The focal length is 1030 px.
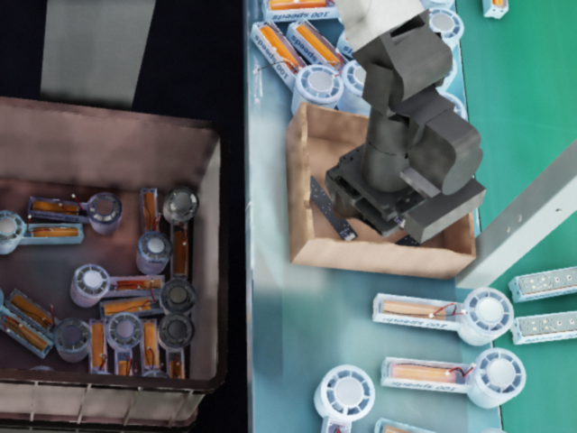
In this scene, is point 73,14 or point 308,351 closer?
point 308,351

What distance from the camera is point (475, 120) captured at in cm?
136.0

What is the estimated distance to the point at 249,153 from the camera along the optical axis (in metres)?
1.248

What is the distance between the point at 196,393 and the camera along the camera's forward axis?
1.442m

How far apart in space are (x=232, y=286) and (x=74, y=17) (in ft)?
2.488

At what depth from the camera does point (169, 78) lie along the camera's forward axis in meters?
2.183

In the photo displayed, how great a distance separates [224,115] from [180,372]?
715 millimetres

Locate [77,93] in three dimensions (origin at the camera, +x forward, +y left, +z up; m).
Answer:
(1.576, 0.324, 0.189)

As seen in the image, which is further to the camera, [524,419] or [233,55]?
[233,55]

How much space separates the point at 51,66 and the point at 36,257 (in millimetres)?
343

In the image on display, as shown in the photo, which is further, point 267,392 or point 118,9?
point 118,9

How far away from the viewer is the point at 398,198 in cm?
108.8

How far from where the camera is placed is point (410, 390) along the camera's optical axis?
1.169 metres

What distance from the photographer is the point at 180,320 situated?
5.359 ft

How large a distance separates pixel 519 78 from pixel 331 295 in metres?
0.443

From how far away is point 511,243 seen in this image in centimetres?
112.1

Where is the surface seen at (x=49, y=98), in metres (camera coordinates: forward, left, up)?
(1.588, 0.370, 0.182)
